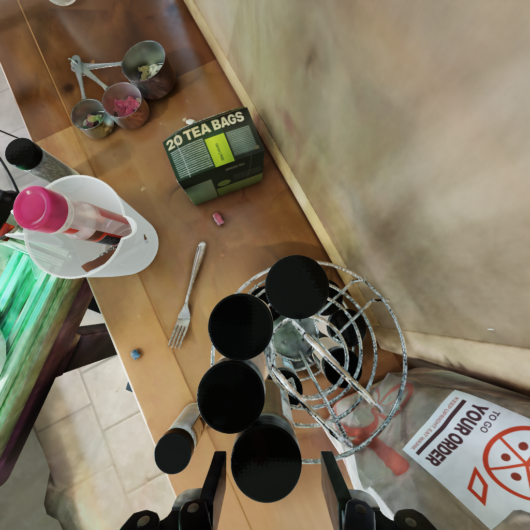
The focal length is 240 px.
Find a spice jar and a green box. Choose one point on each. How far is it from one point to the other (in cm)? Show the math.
Spice jar: pixel (298, 282), depth ≈ 16.4 cm
Green box: pixel (216, 159), depth ≈ 34.4 cm
Offset in the image plane ≈ 19.2 cm
Depth offset = 34.4 - 16.4 = 18.0 cm
Total distance = √(offset in the image plane² + depth offset²) = √(19.2² + 18.0²) = 26.3 cm
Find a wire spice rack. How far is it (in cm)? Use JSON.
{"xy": [298, 348], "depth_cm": 37.1}
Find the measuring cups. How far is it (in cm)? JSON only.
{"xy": [149, 53], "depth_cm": 44.0}
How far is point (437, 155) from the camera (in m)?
0.154
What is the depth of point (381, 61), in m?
0.160
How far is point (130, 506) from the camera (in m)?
1.138
